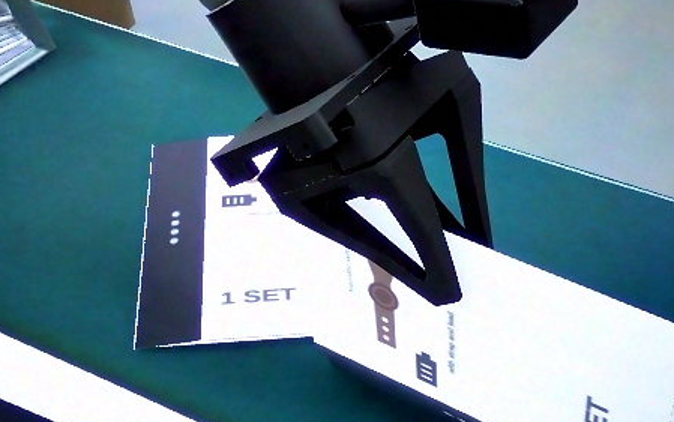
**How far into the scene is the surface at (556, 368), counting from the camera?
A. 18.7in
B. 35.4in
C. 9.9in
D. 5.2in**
A. 18.7in

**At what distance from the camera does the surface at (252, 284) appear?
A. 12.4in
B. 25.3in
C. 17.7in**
B. 25.3in

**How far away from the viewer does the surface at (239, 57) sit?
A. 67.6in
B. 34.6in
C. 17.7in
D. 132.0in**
C. 17.7in

